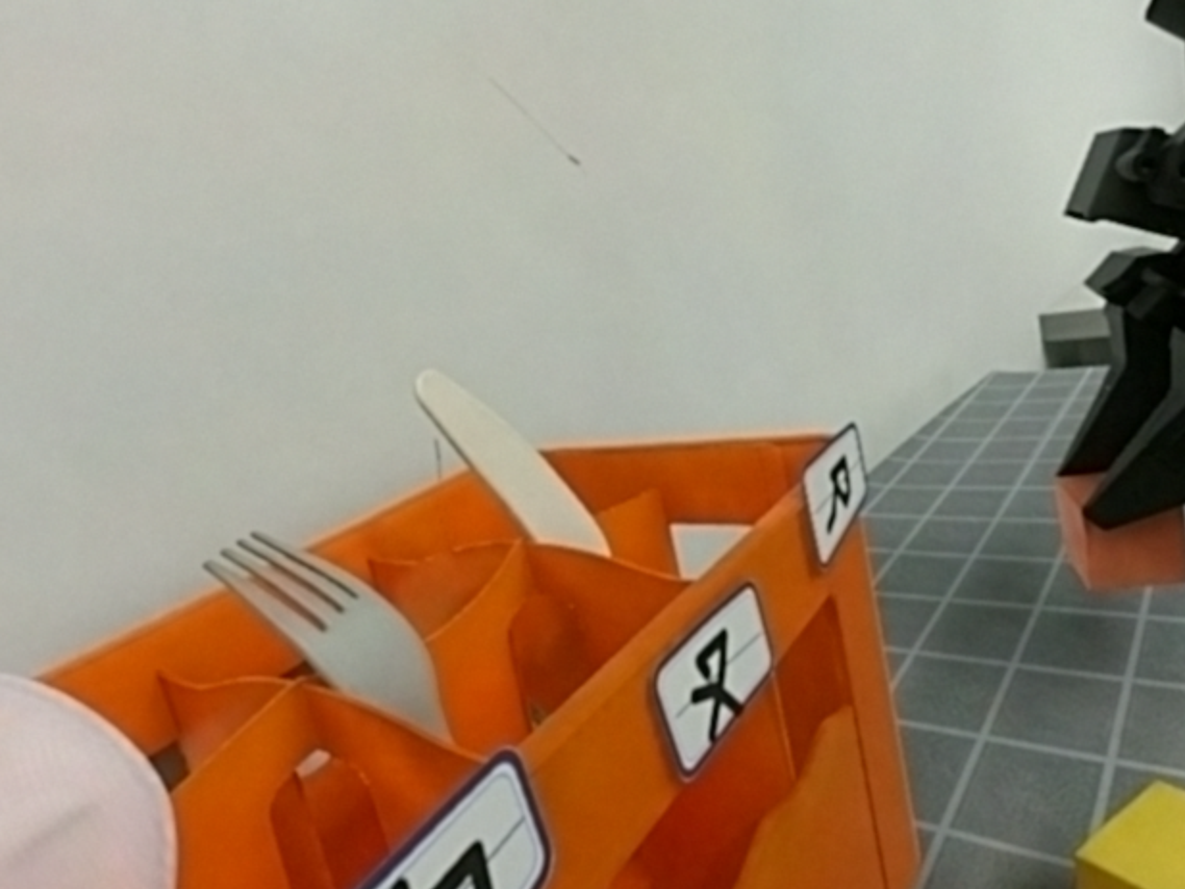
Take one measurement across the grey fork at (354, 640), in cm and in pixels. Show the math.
Real size ≈ 5.5 cm
Edge pixels: (246, 538), (447, 728)
Apparent size = √((447 - 246)² + (728 - 538)²) = 277 px
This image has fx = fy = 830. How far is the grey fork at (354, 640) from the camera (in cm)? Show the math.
Distance from the camera = focal length × real size / apparent size = 830 × 5.5 / 277 = 16.5 cm
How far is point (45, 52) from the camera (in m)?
0.219
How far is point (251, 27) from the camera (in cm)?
26.0
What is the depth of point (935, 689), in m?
0.317
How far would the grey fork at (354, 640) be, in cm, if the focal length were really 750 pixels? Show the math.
Distance from the camera = focal length × real size / apparent size = 750 × 5.5 / 277 = 14.9 cm
